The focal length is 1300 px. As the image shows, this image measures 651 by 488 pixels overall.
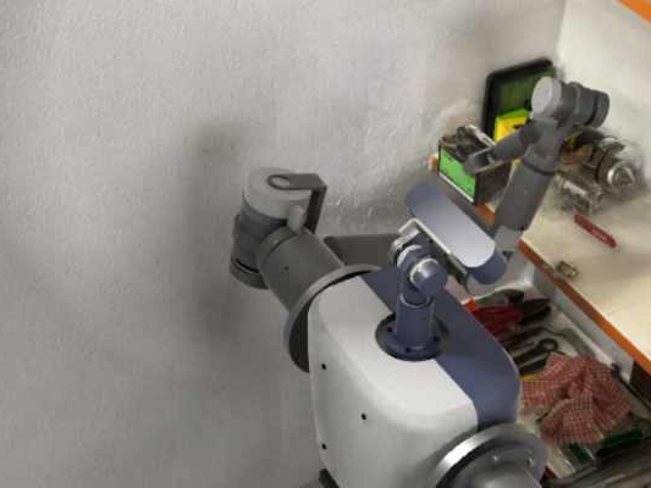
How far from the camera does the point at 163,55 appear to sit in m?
1.96

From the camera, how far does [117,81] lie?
1.95m

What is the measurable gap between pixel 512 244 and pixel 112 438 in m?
0.84

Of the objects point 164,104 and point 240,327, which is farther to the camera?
point 240,327

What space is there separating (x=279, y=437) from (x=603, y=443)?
2.156 ft

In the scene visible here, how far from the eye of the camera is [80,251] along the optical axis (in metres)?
2.09

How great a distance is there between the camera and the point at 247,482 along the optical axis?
2650mm

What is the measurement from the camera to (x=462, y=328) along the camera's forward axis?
1591 millimetres

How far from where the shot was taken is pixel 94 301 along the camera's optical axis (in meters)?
2.17

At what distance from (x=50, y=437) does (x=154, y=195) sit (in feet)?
1.67

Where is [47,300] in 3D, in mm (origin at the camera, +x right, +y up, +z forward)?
(-457, -93, 2116)

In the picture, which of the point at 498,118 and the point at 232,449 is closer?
the point at 498,118

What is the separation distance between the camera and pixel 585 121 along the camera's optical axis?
191.6 centimetres

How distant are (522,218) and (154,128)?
588 mm

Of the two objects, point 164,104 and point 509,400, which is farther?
point 164,104

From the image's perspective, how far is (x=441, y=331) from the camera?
159.7cm

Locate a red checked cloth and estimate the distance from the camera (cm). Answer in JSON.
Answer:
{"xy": [570, 377], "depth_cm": 241.2}

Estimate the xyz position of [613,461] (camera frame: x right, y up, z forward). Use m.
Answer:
(0.512, -0.387, 2.310)

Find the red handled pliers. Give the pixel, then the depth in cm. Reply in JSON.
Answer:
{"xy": [522, 308], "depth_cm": 258.5}
